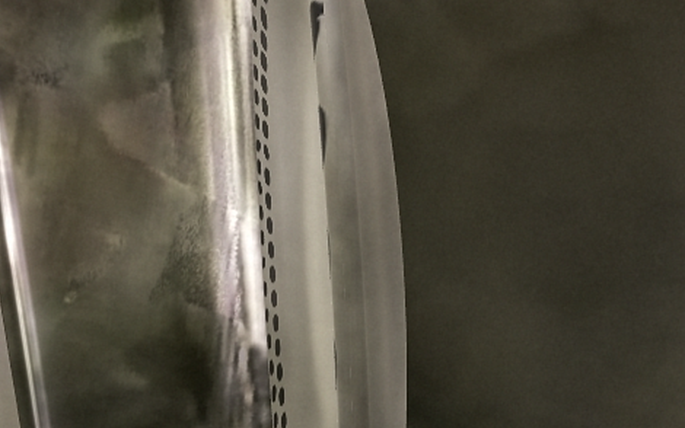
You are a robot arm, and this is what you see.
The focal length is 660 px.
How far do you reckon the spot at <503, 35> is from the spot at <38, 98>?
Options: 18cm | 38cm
18cm
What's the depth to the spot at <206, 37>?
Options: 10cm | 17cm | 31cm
31cm
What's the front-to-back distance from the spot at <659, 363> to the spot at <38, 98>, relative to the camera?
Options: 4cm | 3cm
4cm
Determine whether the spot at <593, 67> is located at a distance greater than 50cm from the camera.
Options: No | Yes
No
